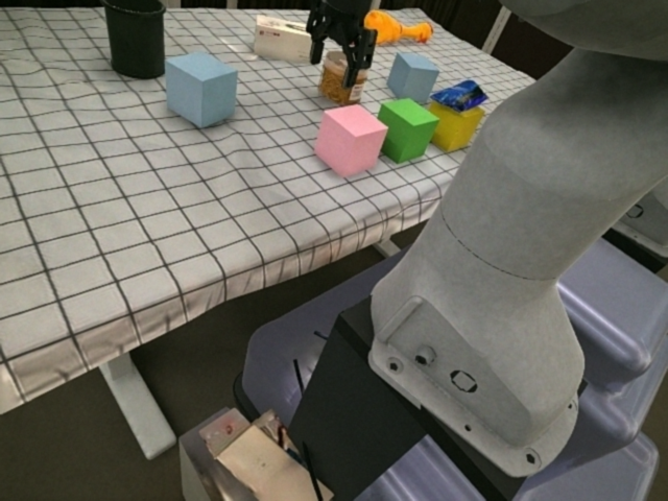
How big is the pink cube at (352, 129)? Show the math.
True span ~ 10.8 cm
Opposite edges: (337, 172), (361, 106)
Span in pixels = sqrt((361 - 337)**2 + (172 - 106)**2) = 70 px
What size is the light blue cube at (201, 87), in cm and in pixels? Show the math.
True span ~ 11.6 cm
Opposite edges: (201, 51), (201, 127)
Span in pixels = 127 - 51 = 76 px
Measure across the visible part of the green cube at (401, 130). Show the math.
True span ~ 10.3 cm
Opposite edges: (389, 157), (415, 102)
Span in pixels = sqrt((415 - 389)**2 + (157 - 102)**2) = 61 px
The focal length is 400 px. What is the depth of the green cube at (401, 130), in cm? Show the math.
Distance = focal length * true span / span in pixels = 400 * 10.3 / 61 = 67.5 cm
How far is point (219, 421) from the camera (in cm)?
63.6
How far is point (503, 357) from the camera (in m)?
0.306
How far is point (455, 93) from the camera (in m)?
0.674
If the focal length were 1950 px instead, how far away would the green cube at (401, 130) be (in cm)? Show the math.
Distance = focal length * true span / span in pixels = 1950 * 10.3 / 61 = 329.3 cm
